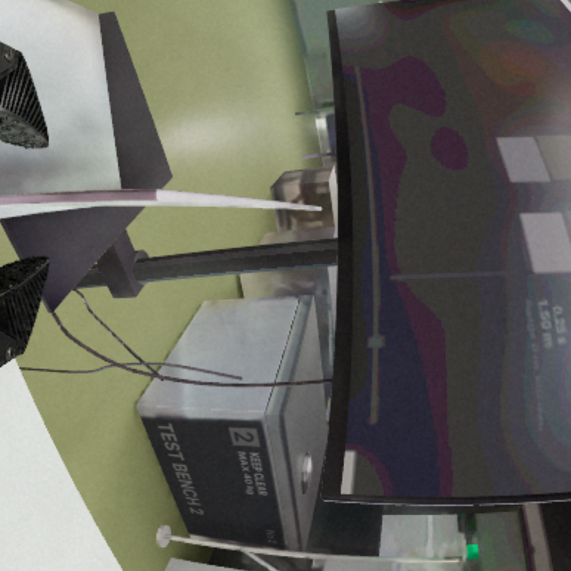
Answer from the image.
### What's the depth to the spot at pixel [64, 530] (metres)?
0.552 m

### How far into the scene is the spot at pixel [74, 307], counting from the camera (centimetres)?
171.2 cm

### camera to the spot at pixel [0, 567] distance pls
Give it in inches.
16.4 in

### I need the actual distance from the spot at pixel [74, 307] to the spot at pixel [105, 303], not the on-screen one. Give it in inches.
9.1 in

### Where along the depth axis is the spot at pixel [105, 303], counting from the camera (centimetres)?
193.7 cm

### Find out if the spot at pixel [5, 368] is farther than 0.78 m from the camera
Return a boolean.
false

